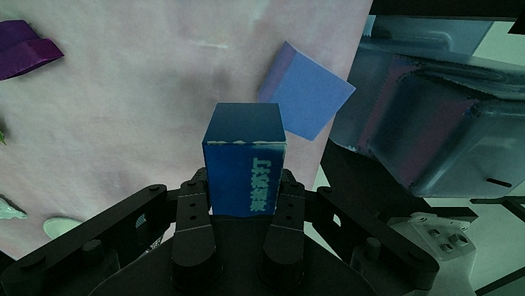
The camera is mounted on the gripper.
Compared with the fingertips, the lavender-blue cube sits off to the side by 6.5 centimetres right.
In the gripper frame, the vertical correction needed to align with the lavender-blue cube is 6.3 centimetres up.
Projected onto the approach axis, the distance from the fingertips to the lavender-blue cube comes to 4.3 centimetres.
